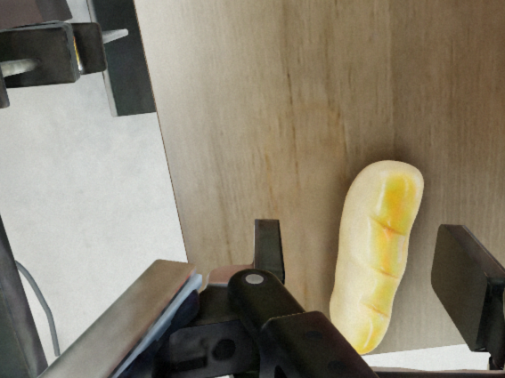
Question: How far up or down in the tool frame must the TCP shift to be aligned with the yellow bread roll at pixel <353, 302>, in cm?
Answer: down: 6.2

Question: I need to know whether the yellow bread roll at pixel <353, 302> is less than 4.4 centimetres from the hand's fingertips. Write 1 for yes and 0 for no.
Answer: 0

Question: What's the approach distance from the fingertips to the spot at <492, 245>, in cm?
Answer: 9.1

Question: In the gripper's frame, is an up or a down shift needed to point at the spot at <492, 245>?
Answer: down

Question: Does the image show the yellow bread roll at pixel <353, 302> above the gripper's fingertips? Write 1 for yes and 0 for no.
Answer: 0

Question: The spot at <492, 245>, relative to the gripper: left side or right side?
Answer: right

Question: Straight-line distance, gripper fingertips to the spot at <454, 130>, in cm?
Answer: 11.0

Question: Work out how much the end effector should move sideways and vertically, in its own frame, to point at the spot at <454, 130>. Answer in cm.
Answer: right: 6.0; up: 1.6

